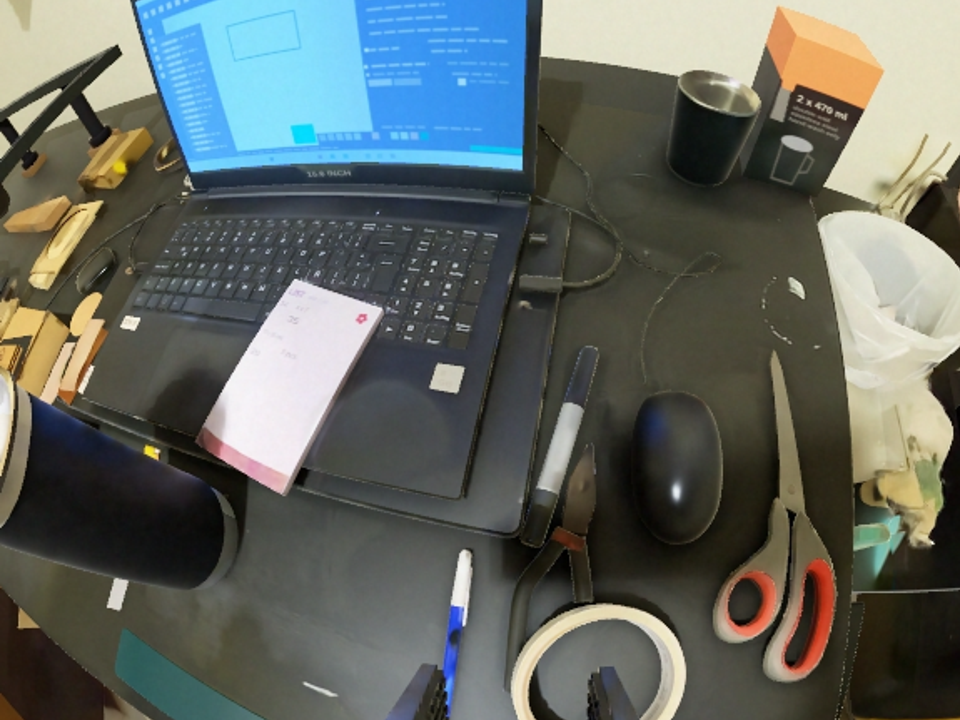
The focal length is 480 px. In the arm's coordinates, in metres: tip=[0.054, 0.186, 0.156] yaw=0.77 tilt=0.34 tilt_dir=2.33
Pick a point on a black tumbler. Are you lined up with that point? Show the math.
Black tumbler: at (147, 500)
Spot straight below the gripper: (524, 652)
Gap right in the picture ≈ -0.197 m
Gap up in the picture ≈ 0.058 m
Picture right, in the arm's axes = (cos(yaw), sin(yaw)) = (cos(0.77), sin(0.77)) = (0.718, 0.696)
Picture up, in the arm's axes = (-sin(yaw), cos(yaw)) = (-0.696, 0.718)
Move = gap right × picture right + gap up × picture up = -0.197 × (0.718, 0.696) + 0.058 × (-0.696, 0.718) = (-0.182, -0.095) m
Target = tip + move = (0.054, 0.186) + (-0.182, -0.095) = (-0.128, 0.091) m
Distance to move = √((-0.182)² + (-0.095)²) = 0.205 m
Lined up (within 0.02 m)? 0.205 ≥ 0.02, so no
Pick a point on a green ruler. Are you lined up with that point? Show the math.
Green ruler: at (179, 699)
Spot straight below the gripper: (524, 652)
Gap right in the picture ≈ -0.244 m
Gap up in the picture ≈ -0.074 m
Picture right, in the arm's axes = (cos(yaw), sin(yaw)) = (cos(0.77), sin(0.77)) = (0.718, 0.696)
Picture up, in the arm's axes = (-sin(yaw), cos(yaw)) = (-0.696, 0.718)
Move = gap right × picture right + gap up × picture up = -0.244 × (0.718, 0.696) + (-0.074) × (-0.696, 0.718) = (-0.124, -0.223) m
Target = tip + move = (0.054, 0.186) + (-0.124, -0.223) = (-0.070, -0.037) m
Distance to move = √((-0.124)² + (-0.223)²) = 0.255 m
Lined up (within 0.02 m)? 0.255 ≥ 0.02, so no
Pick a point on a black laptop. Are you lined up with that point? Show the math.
Black laptop: at (264, 112)
Spot straight below the gripper: (524, 652)
Gap right in the picture ≈ -0.221 m
Gap up in the picture ≈ 0.371 m
Picture right, in the arm's axes = (cos(yaw), sin(yaw)) = (cos(0.77), sin(0.77)) = (0.718, 0.696)
Picture up, in the arm's axes = (-sin(yaw), cos(yaw)) = (-0.696, 0.718)
Move = gap right × picture right + gap up × picture up = -0.221 × (0.718, 0.696) + 0.371 × (-0.696, 0.718) = (-0.417, 0.113) m
Target = tip + move = (0.054, 0.186) + (-0.417, 0.113) = (-0.363, 0.299) m
Distance to move = √((-0.417)² + 0.113²) = 0.432 m
Lined up (within 0.02 m)? 0.432 ≥ 0.02, so no
